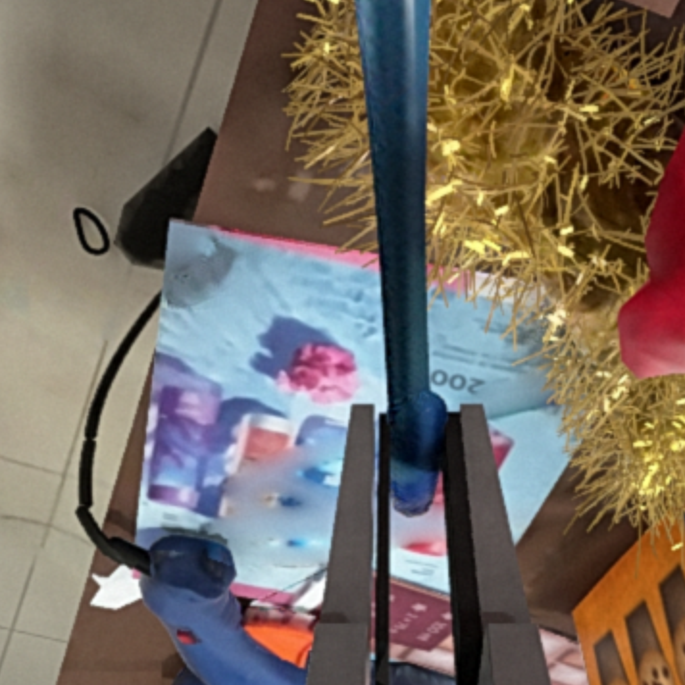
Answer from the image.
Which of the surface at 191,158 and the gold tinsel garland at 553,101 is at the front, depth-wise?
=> The gold tinsel garland at 553,101
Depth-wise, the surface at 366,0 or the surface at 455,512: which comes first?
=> The surface at 366,0
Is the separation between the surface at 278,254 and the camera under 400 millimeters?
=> Yes
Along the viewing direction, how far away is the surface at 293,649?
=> 404 millimeters
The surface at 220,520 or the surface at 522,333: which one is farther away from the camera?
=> The surface at 220,520
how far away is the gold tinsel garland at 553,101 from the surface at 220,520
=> 237 millimeters
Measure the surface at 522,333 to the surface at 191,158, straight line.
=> 755 millimeters
